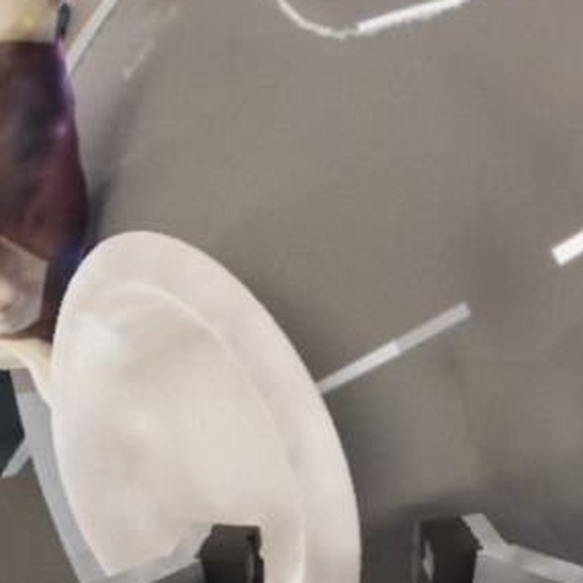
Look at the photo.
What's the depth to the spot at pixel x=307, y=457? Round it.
7 cm.

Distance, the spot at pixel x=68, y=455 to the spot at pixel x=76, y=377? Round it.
4 cm.

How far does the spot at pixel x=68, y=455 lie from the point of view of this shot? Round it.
15 cm.

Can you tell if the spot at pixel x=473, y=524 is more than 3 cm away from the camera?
Yes.

